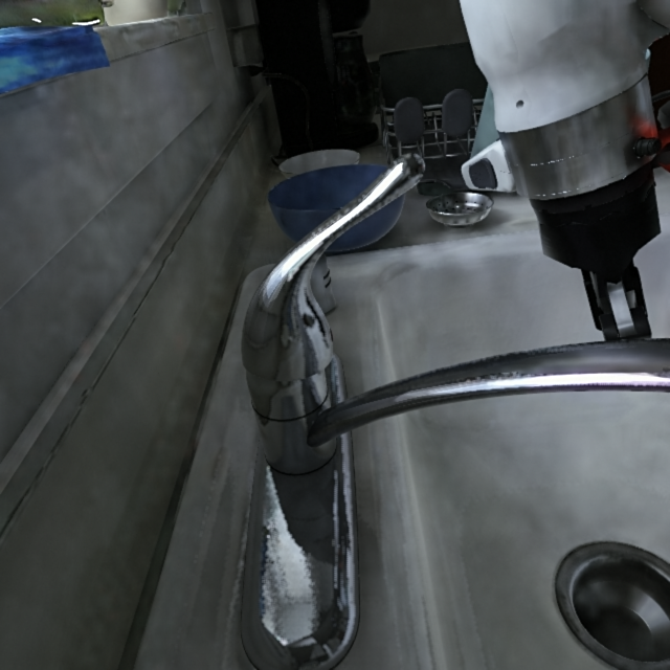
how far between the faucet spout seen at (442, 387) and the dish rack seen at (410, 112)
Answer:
55.2 cm.
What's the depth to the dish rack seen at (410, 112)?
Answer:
67.4 cm.
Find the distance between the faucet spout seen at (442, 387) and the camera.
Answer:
21.9 cm.
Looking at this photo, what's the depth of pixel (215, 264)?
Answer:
58.4 cm.
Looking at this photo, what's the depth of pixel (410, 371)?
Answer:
61.1 cm.
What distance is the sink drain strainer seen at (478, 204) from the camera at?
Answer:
66.4 cm.
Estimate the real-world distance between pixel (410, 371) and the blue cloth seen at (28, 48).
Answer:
47.8 cm.
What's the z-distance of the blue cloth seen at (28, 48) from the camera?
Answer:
21.5 cm.
